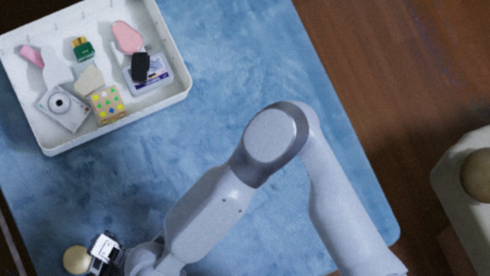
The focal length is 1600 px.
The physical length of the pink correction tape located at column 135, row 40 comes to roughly 0.2 ft.
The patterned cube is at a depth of 10.1 ft.
